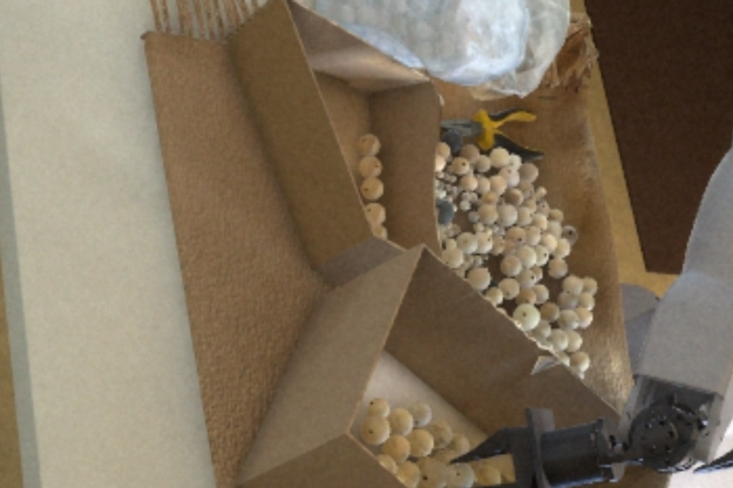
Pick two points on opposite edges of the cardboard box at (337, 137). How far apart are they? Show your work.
True span ≈ 19.6 cm
Endpoints: (270, 164), (439, 98)
Apparent span = √((439 - 270)² + (164 - 98)²) = 181 px
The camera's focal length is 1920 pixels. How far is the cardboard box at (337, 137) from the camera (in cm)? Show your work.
Distance = focal length · true span / apparent span = 1920 · 19.6 / 181 = 207.9 cm
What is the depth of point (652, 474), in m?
2.04
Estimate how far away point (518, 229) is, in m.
2.22
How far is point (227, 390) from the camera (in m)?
1.88
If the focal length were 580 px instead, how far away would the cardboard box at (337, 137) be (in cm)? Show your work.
Distance = focal length · true span / apparent span = 580 · 19.6 / 181 = 62.8 cm
